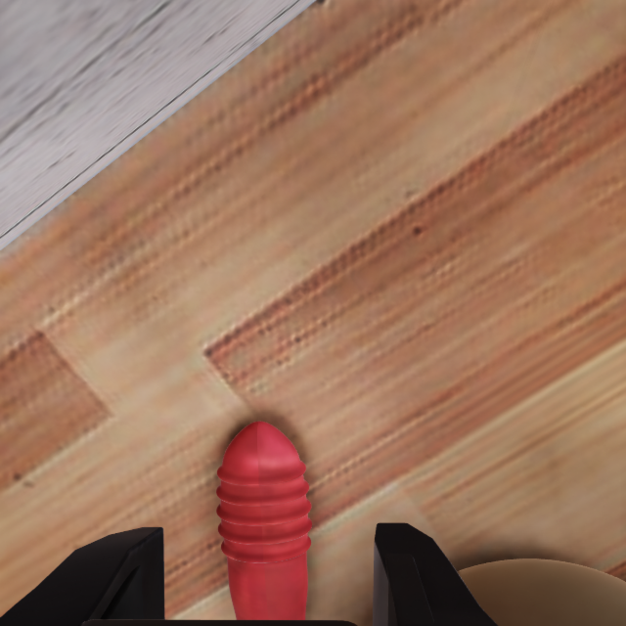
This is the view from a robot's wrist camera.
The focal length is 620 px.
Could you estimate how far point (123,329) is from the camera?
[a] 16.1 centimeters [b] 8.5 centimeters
a
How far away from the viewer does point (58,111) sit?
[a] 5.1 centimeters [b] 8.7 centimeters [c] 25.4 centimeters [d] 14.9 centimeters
b
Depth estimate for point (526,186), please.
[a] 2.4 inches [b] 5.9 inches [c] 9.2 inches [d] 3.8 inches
b
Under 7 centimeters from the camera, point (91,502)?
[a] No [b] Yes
a
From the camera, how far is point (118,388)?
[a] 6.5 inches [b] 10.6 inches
a
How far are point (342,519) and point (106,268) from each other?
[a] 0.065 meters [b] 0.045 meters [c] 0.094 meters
c
